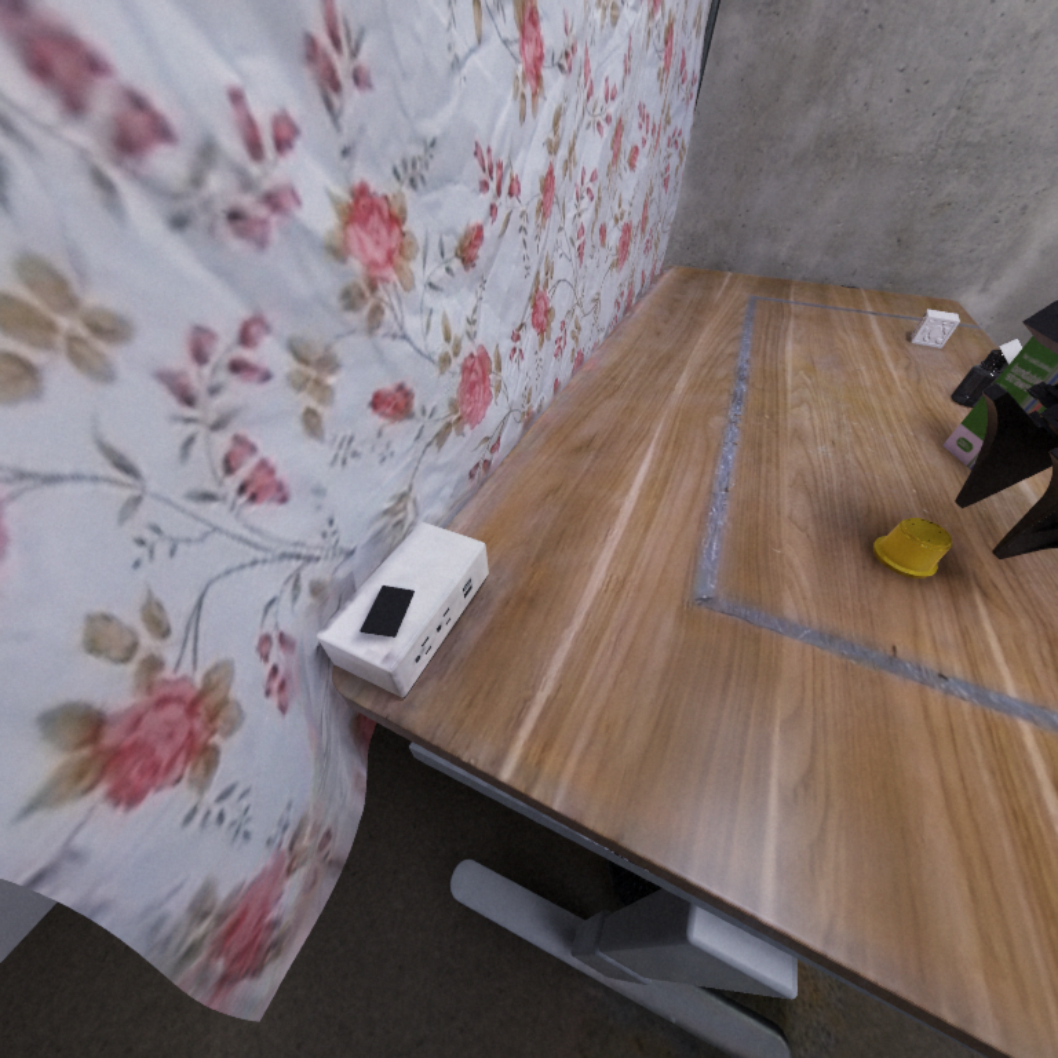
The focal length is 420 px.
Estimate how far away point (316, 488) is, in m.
0.33
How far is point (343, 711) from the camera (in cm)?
40.3
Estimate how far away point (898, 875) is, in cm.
25.9
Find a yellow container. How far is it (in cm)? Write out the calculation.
Pixel: (905, 540)
Edges: (895, 572), (927, 520)
Apparent size = √((927 − 895)² + (572 − 520)²) = 61 px
True size ≈ 6.1 cm
Distance from the camera = focal length × true size / apparent size = 420 × 6.1 / 61 = 42.0 cm
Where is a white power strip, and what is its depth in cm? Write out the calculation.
Pixel: (391, 612)
Edges: (355, 674), (452, 532)
Apparent size = √((452 − 355)² + (674 − 532)²) = 172 px
True size ≈ 14.2 cm
Distance from the camera = focal length × true size / apparent size = 420 × 14.2 / 172 = 34.7 cm
